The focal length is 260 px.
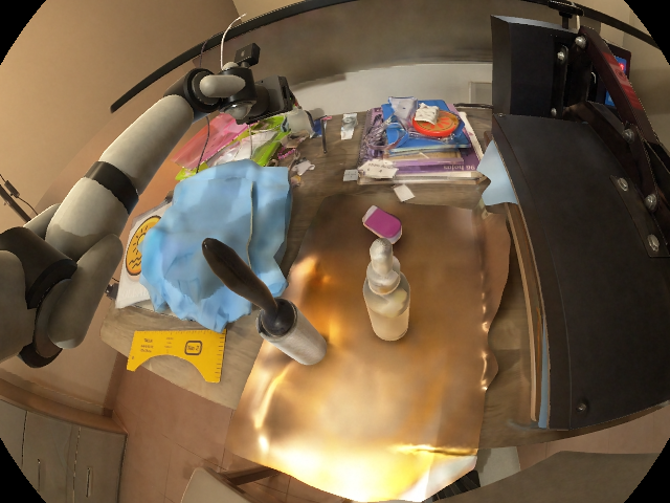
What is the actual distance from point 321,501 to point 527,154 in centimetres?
113.5

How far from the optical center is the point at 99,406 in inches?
36.78

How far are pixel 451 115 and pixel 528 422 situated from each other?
46.4cm

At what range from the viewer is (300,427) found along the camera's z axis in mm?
236

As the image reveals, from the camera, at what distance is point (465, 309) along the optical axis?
275 millimetres

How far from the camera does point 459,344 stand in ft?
0.835

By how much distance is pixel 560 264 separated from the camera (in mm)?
155

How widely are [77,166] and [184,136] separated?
0.977 m

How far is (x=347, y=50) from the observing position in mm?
663

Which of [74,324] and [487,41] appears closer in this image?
[74,324]

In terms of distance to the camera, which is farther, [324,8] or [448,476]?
[324,8]

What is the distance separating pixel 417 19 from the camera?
0.537 metres

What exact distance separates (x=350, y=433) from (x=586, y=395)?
219mm

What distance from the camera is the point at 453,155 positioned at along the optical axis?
1.255 ft

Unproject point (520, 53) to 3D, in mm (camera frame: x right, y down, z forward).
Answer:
(285, -303, 252)

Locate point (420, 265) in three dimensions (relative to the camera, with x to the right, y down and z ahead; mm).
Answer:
(108, 18, 323)
